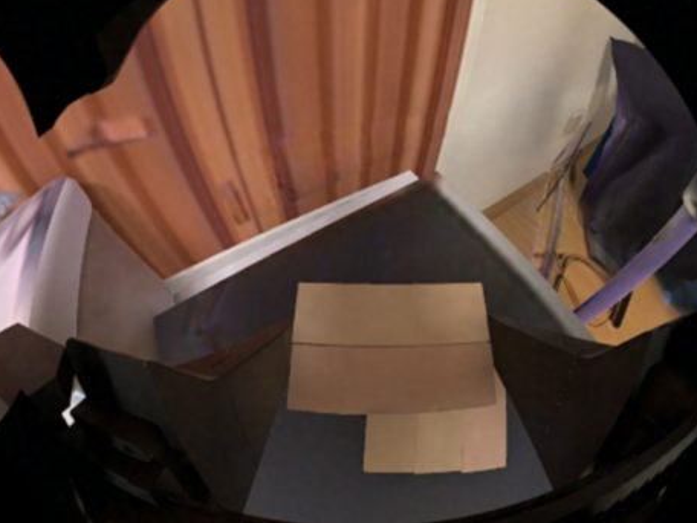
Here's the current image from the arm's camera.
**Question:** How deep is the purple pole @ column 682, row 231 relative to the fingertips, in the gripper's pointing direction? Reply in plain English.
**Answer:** The forward offset of the purple pole from the gripper's fingertips along the tool axis is 0.072 metres.

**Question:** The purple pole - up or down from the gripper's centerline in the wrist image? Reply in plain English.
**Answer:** For the fingers to point right at the purple pole, the wrist-cam view says move up.

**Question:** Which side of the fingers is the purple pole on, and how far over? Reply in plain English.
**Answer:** Seen from the wrist camera, the purple pole is offset from the fingertips by 0.331 metres right.

